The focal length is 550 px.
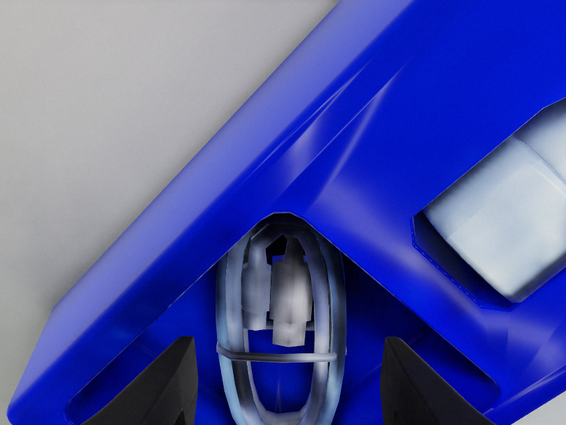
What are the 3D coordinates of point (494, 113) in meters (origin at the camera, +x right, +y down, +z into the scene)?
(0.031, -0.014, 0.080)

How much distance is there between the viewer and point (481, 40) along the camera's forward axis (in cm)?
7.5

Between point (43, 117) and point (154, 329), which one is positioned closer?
point (43, 117)

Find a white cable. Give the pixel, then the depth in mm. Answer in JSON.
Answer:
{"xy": [251, 277], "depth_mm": 115}

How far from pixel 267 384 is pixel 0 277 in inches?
2.79

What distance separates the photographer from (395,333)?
13.4 cm

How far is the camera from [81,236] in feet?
0.415

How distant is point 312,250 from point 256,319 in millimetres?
22

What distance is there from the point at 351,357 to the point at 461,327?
4.5cm

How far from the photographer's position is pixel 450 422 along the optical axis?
0.076 m

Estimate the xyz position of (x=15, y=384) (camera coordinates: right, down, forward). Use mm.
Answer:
(-72, 46, 148)

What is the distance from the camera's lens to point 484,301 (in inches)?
3.83

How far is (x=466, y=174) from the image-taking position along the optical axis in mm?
89

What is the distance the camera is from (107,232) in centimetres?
12.6

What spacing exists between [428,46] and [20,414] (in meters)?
0.102

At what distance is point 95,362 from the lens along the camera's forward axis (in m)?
0.103

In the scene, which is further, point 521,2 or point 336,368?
point 336,368

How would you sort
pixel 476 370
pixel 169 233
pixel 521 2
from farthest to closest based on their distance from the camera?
1. pixel 476 370
2. pixel 169 233
3. pixel 521 2
